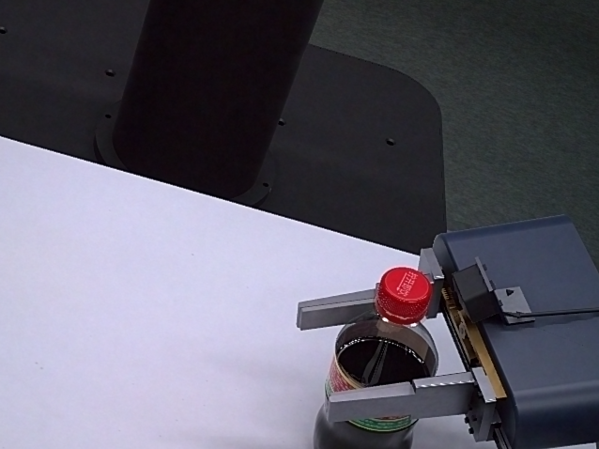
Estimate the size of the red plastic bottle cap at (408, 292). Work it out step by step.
Real size ≈ 3.0 cm
Edges: (378, 285), (429, 298)
Size in pixels = √((429 − 378)² + (298 − 285)²) = 53 px
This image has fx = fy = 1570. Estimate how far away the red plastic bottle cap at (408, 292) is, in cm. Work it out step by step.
Depth = focal length × real size ÷ size in pixels = 1570 × 3.0 ÷ 53 = 88.9 cm
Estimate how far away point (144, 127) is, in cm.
154.0
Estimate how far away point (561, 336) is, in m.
0.910
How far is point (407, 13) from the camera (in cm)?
279.5
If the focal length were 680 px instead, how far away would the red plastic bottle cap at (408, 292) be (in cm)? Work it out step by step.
Depth = focal length × real size ÷ size in pixels = 680 × 3.0 ÷ 53 = 38.5 cm
